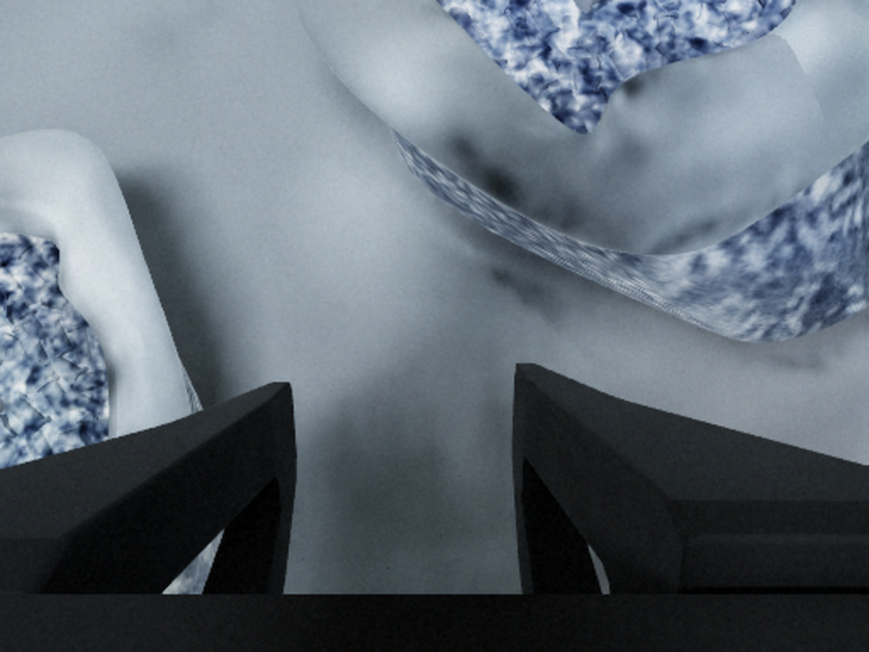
gripper translation to the point at (672, 201) - Right 49 mm, then up 8 mm, then forward 66 mm.
the point at (852, 231) horizontal side vs hand - Right.
depth to the point at (676, 231) - 195 mm.
fingertip advance needed to reach the point at (852, 231) - 90 mm.
the point at (676, 231) lateral offset from the gripper axis - Right 51 mm.
